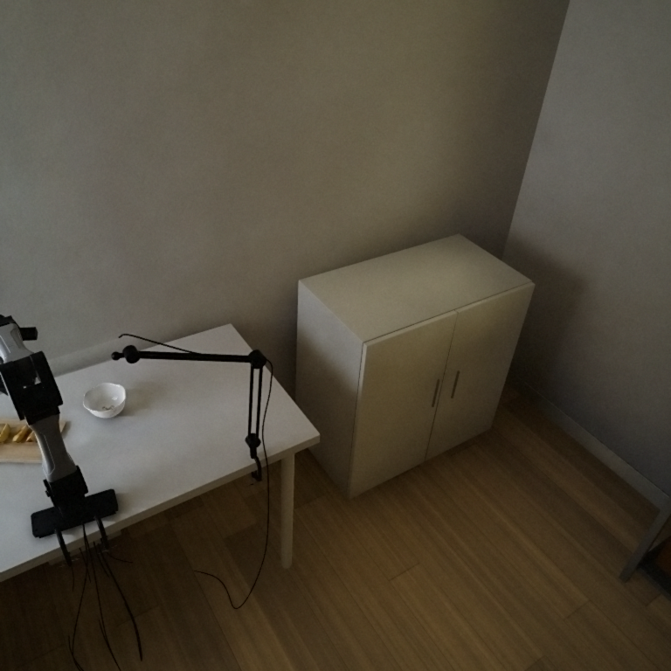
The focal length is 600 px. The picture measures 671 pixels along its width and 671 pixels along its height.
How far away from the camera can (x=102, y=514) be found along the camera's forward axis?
4.962 feet

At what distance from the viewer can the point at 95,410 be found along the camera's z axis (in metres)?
1.80

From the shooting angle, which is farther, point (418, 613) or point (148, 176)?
point (418, 613)

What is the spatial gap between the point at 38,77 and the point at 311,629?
1.85 metres

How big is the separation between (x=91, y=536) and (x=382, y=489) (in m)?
1.34

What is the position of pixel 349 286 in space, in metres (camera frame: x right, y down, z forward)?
(0.050, -0.182, 2.226)

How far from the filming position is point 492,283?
90.49 inches

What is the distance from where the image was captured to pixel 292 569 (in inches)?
88.33

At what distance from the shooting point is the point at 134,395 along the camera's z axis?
1.88 meters

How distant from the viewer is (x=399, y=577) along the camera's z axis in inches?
88.24

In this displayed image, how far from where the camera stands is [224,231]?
1.97m

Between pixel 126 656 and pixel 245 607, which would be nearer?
pixel 126 656

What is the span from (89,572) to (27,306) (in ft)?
3.42

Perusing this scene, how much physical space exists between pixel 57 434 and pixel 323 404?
117.5 centimetres

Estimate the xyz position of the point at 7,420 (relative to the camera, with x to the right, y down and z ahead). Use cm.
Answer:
(-95.0, 24.7, 175.0)

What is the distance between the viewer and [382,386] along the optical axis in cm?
213.4

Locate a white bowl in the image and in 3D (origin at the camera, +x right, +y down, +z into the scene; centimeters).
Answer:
(108, 400), at (-68.9, 19.8, 183.7)

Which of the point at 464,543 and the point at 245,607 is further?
the point at 464,543
